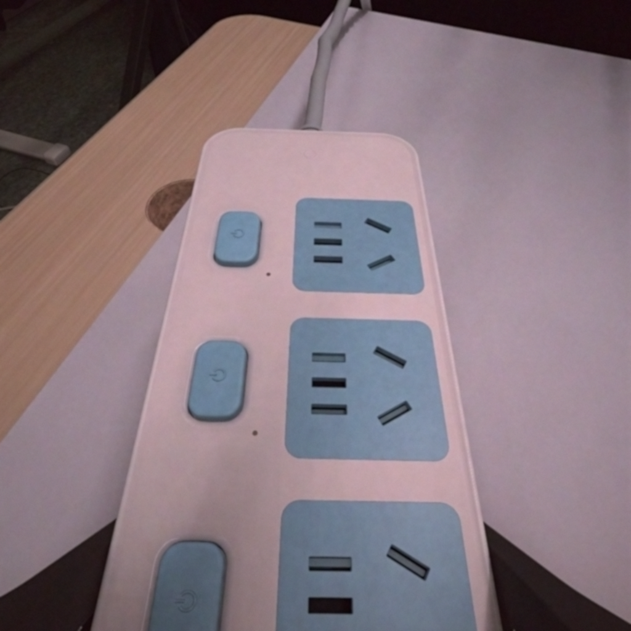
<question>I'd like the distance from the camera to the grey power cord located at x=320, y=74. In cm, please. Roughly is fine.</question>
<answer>~20 cm</answer>
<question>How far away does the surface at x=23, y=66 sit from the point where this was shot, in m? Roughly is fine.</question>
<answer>~1.52 m</answer>
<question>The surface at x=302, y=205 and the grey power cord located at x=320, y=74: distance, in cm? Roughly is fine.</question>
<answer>~10 cm</answer>
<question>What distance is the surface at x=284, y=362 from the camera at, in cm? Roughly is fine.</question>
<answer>~10 cm</answer>
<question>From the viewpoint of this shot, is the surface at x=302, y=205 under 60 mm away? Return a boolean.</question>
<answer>False</answer>
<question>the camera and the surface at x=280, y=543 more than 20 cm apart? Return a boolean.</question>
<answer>False</answer>
